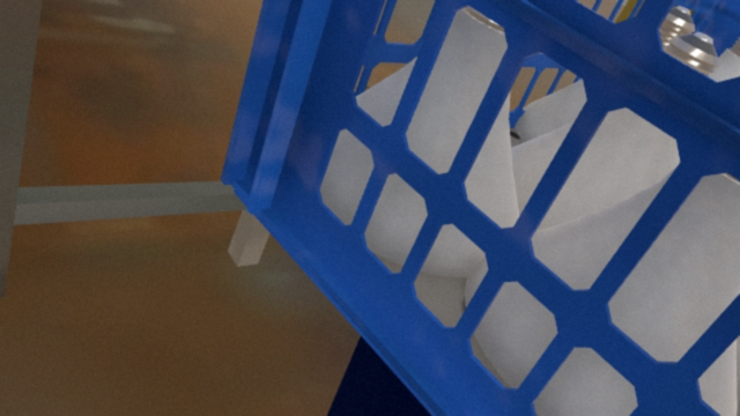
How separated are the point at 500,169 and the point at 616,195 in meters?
0.080

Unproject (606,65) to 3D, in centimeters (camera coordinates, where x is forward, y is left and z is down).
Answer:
(16.0, -6.0, -3.6)

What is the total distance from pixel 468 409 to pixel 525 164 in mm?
167

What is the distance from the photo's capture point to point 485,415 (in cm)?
21.8

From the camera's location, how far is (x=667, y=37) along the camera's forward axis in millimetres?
420

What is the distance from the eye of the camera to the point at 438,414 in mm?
225

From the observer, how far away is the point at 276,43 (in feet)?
0.836

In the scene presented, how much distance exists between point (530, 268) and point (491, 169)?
3.63 inches

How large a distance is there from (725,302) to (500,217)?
9.5 cm

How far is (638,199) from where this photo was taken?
0.789ft

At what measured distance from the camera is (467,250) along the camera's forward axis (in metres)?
0.274

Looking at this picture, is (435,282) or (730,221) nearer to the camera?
(730,221)

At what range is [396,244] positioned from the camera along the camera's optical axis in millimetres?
265

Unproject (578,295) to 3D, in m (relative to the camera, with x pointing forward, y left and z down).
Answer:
(0.184, -0.061, 0.025)

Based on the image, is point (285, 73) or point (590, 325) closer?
point (590, 325)

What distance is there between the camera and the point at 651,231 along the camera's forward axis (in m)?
0.166

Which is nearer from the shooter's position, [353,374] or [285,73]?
[285,73]

